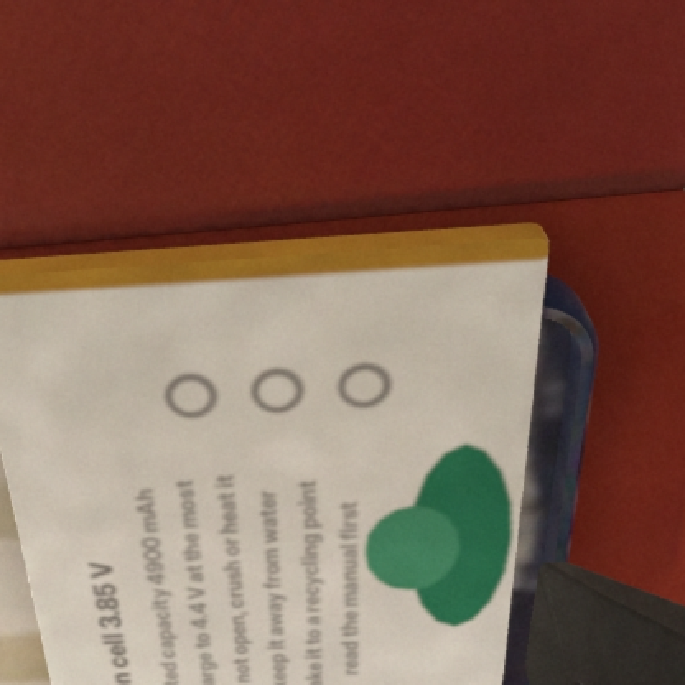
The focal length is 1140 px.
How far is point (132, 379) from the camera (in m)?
0.13
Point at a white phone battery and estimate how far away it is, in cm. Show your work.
Pixel: (219, 432)
Edges: (18, 529), (521, 494)
Size in pixels = sqrt((521 - 18)^2 + (529 - 494)^2) = 504 px
Physical size: about 6.3 cm
Depth = focal length * physical size / size in pixels = 1140 * 6.3 / 504 = 14.2 cm
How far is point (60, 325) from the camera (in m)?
0.13
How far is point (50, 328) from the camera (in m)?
0.13
